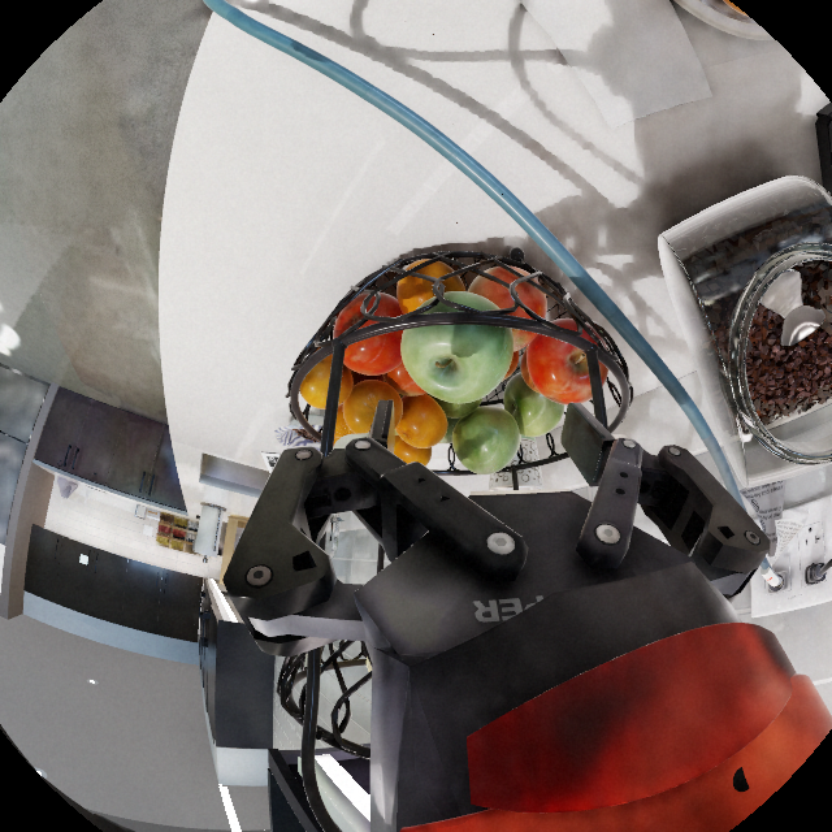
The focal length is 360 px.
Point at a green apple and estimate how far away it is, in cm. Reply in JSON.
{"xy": [486, 350], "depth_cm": 19.4}
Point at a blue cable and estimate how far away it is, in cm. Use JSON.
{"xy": [654, 364], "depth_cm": 14.9}
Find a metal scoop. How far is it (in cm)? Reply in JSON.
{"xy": [798, 317], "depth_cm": 14.3}
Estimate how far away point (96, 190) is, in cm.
82.5
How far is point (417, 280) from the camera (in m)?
0.234
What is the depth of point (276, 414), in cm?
57.6
